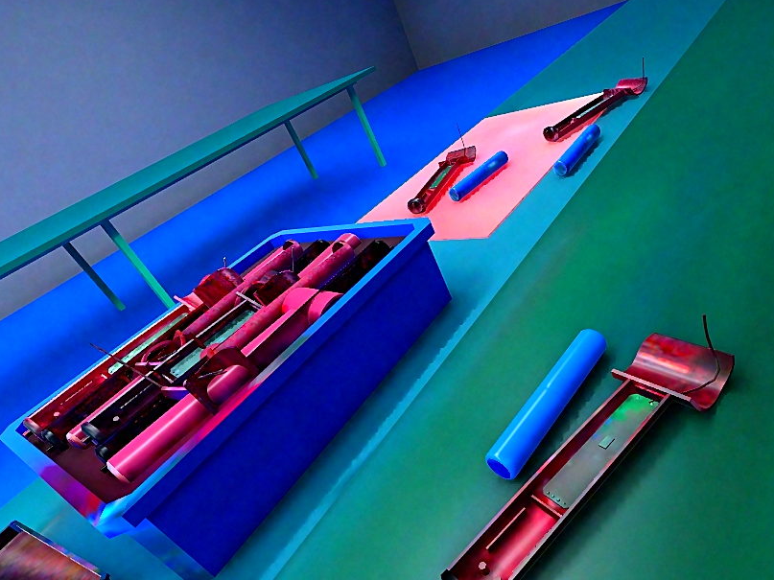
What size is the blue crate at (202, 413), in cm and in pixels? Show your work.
Actual size: about 39.8 cm
Edges: (91, 523), (370, 222)
Size in pixels = sqrt((370 - 91)^2 + (523 - 222)^2) = 410 px
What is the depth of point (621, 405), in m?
0.349
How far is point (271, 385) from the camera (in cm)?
38.8
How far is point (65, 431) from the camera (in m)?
0.462
